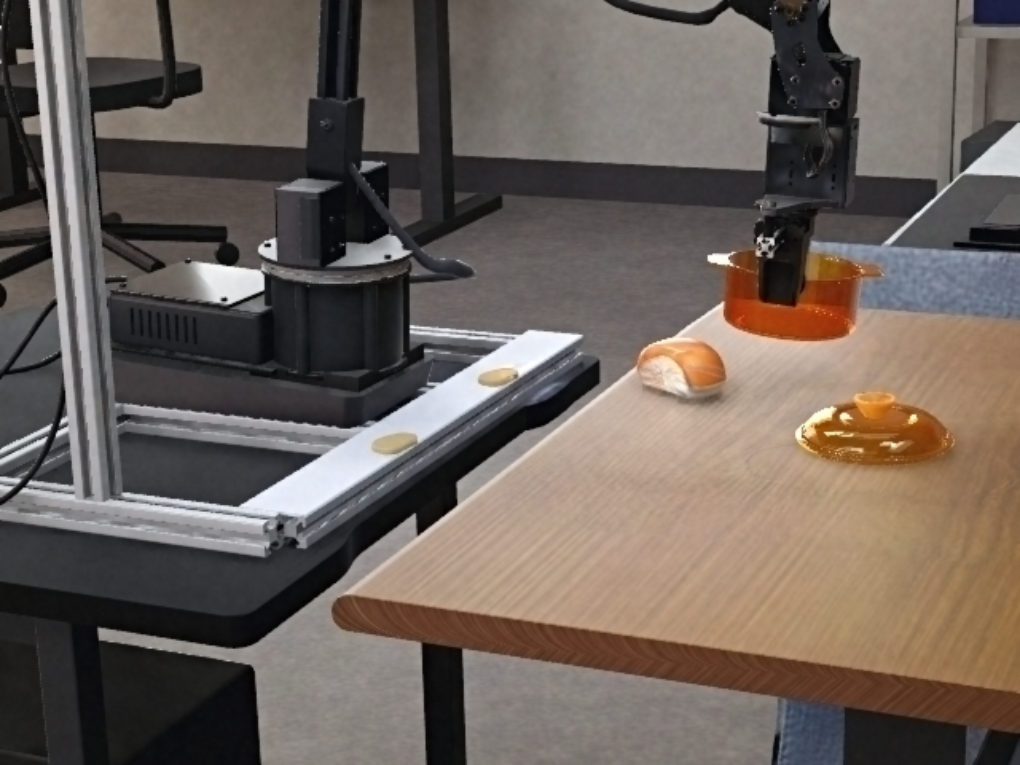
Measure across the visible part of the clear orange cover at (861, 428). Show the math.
Real size ~ 8.1 cm
Opposite edges: (798, 428), (945, 428)
Size in pixels = 945 - 798 = 147 px
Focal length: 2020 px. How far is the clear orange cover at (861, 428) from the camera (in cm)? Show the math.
Depth = focal length * real size / size in pixels = 2020 * 8.1 / 147 = 111.3 cm
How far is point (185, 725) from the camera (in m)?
1.306
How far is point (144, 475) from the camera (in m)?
1.243
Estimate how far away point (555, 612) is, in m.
0.918
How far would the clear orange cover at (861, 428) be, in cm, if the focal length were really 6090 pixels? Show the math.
Depth = focal length * real size / size in pixels = 6090 * 8.1 / 147 = 335.6 cm
